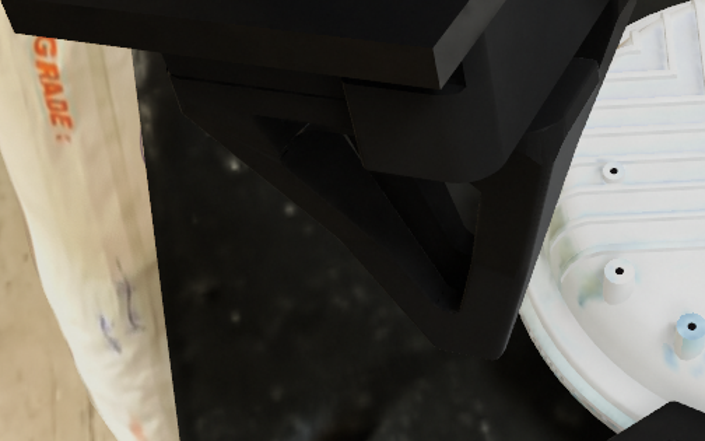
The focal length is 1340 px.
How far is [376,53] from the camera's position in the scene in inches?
6.37

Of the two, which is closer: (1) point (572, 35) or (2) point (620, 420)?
(1) point (572, 35)

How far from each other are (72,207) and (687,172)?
83.5 cm

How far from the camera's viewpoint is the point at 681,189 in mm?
357

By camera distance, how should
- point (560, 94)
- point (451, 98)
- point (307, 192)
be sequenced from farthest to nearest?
point (307, 192), point (560, 94), point (451, 98)

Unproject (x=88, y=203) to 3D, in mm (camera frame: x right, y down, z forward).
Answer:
(-214, -13, 1125)

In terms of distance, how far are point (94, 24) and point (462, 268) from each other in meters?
0.105

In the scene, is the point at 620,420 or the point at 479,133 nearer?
the point at 479,133

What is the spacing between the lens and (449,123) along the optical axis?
174mm

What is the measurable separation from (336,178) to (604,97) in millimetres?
164

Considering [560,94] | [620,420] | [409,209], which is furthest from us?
[620,420]

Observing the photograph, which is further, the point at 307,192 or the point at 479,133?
the point at 307,192

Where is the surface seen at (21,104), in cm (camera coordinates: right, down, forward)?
(-24.1, -8.4, 101.8)

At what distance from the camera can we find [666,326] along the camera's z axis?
0.336 meters

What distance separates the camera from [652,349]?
338 mm

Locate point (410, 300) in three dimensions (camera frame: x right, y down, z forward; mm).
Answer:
(11, 15, 252)

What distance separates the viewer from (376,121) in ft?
0.590

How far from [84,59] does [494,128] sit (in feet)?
2.746

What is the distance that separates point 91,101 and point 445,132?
86.5 cm

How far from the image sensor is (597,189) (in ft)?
1.179

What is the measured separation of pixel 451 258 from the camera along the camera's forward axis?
0.264 metres

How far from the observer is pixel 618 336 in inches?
13.59

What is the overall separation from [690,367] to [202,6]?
20.0 centimetres
